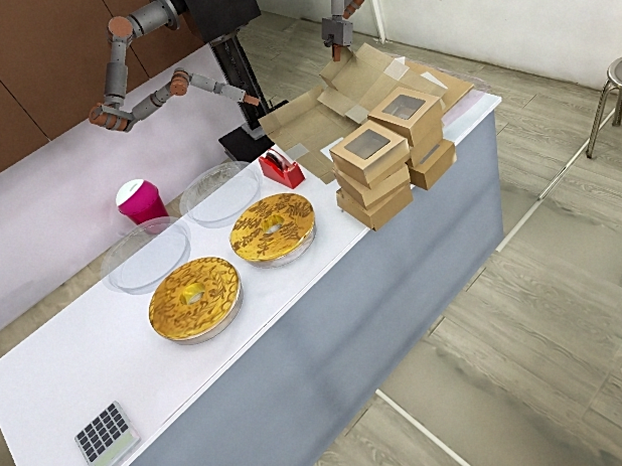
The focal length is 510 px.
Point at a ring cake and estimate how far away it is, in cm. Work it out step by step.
Position in the image: (255, 245)
Edges: (232, 247), (312, 207)
Span in the image = sqrt((312 - 232)^2 + (247 - 207)^2) = 89 px
Real span: about 27.2 cm
Distance from the camera = focal length * real span / span in the image = 510 * 27.2 / 89 = 155.9 cm
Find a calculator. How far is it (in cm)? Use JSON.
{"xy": [116, 440], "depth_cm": 124.9}
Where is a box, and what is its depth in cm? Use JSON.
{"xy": [393, 183], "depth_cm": 152.7}
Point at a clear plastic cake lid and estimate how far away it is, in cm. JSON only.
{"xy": [151, 247], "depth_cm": 174.6}
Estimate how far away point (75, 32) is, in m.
2.27
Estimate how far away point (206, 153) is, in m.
3.32
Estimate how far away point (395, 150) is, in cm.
147.0
